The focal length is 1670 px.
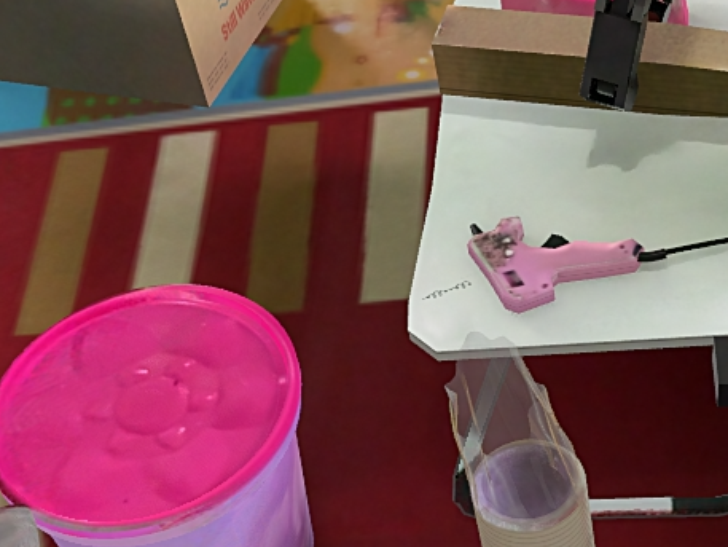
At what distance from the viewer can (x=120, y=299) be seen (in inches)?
58.92

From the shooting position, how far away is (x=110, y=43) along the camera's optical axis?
205.2cm

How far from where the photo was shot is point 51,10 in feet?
6.724

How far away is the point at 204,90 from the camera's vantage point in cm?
204.9

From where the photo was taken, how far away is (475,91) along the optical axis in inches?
62.94

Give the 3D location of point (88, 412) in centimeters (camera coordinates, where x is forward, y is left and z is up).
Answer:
(141.6, 23.3, -11.7)

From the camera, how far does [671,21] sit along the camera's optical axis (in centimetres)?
162.8

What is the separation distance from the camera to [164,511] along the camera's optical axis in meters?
1.324

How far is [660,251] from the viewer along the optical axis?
4.692ft

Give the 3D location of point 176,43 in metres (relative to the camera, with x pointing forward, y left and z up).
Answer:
(2.007, 0.224, 0.273)

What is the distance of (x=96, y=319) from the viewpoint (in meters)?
1.495

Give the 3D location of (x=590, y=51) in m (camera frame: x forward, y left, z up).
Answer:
(1.437, -0.193, 0.189)
